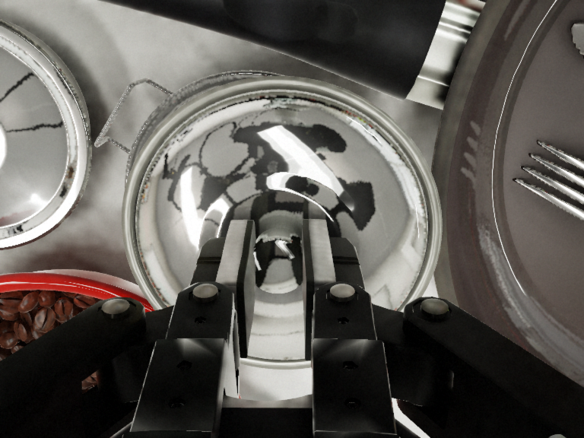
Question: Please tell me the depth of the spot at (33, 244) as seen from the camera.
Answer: 29.9 centimeters from the camera.

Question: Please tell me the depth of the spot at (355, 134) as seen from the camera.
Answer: 17.2 centimeters from the camera.

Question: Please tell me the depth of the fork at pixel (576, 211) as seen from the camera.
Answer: 27.5 centimeters from the camera.

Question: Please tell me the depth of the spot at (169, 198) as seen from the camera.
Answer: 17.9 centimeters from the camera.

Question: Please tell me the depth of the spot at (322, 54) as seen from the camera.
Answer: 20.1 centimeters from the camera.

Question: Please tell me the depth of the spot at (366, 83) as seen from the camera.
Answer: 22.0 centimeters from the camera.

